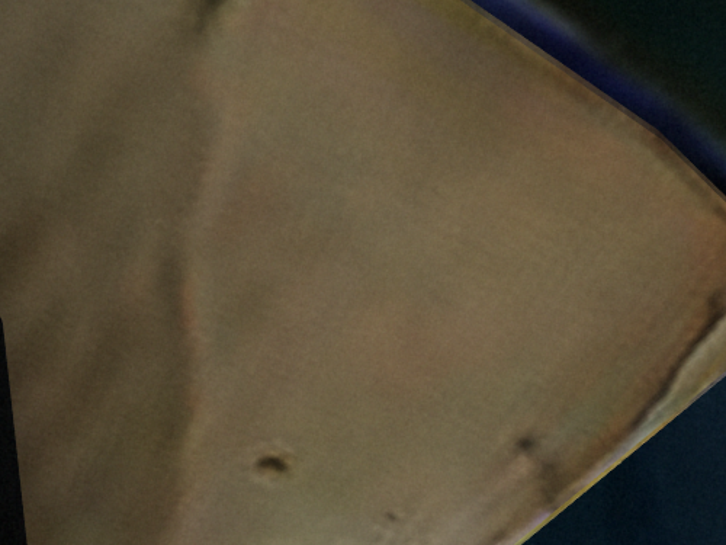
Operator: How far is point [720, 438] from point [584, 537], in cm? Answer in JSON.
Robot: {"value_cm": 10.5}
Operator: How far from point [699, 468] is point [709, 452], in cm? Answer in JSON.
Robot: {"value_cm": 1.9}
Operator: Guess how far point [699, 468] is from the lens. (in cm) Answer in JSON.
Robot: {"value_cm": 42.3}
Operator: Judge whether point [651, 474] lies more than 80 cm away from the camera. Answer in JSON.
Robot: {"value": false}
